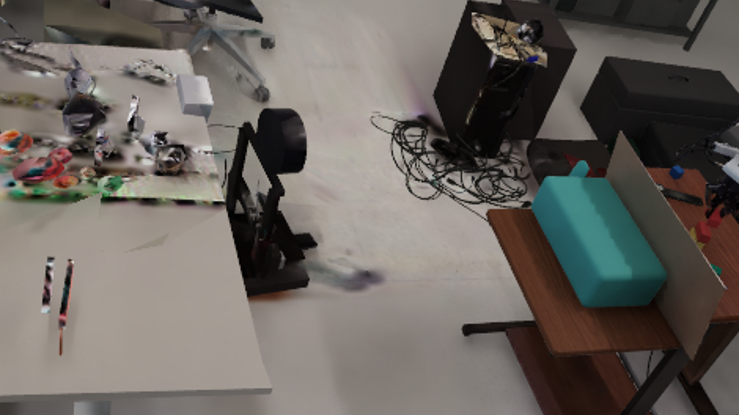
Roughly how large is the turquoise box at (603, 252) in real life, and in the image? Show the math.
True span ≈ 42.5 cm
Edge pixels: (562, 176), (633, 306)
Span in pixels = √((633 - 562)² + (306 - 176)²) = 148 px
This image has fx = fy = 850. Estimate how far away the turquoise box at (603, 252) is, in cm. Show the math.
Distance = focal length × true span / span in pixels = 850 × 42.5 / 148 = 244.1 cm
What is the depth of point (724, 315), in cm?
220.9
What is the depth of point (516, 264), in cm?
233.5
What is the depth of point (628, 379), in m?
2.91
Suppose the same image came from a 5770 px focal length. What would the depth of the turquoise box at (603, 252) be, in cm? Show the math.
Distance = focal length × true span / span in pixels = 5770 × 42.5 / 148 = 1656.9 cm
